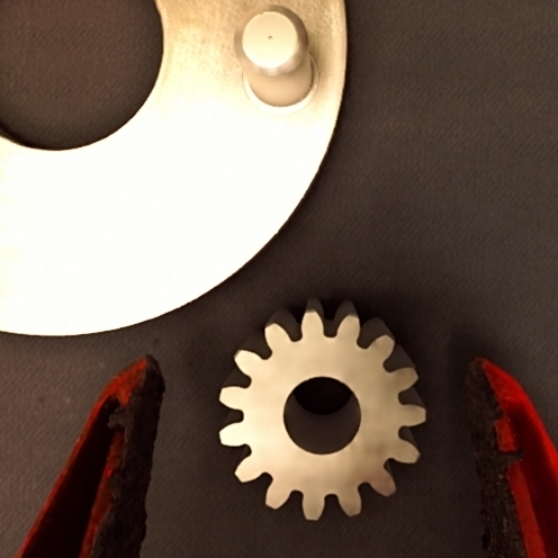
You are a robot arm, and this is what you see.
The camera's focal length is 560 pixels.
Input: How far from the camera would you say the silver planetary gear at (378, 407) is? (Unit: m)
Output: 0.114 metres
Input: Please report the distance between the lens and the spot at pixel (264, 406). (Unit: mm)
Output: 116 millimetres
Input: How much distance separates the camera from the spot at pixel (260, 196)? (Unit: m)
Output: 0.130 metres
